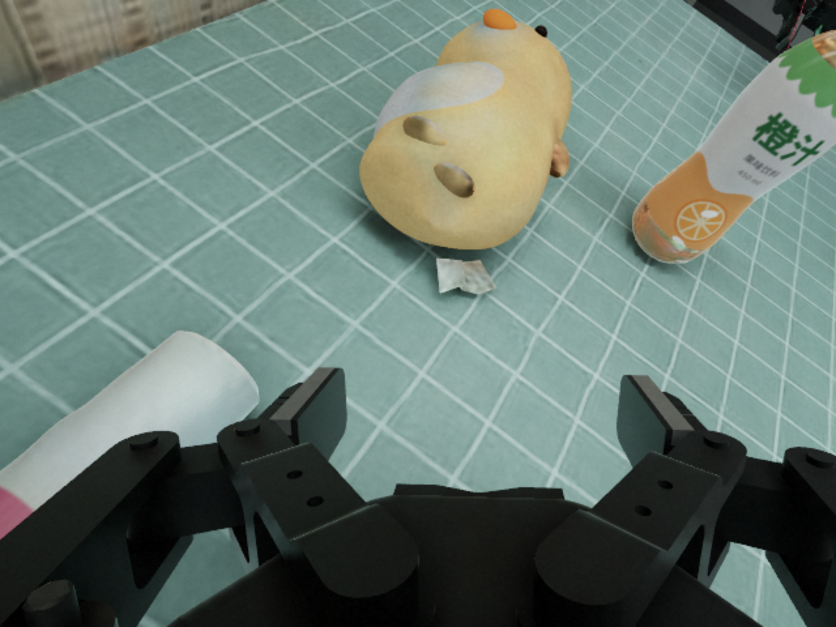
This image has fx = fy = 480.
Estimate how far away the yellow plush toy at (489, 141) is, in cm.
28.1
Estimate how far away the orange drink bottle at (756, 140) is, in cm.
31.3
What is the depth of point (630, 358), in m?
0.34
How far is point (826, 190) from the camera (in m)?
0.60
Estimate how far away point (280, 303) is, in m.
0.26
